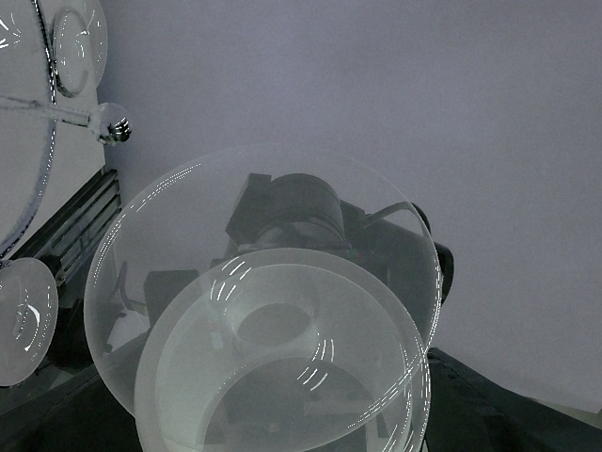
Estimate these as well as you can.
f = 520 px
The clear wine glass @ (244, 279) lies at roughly 8.4 cm from the camera.
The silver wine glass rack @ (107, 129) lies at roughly 17.4 cm from the camera.
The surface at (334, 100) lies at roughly 73.2 cm from the camera.
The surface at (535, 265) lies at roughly 81.6 cm from the camera.
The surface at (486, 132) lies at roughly 71.2 cm from the camera.
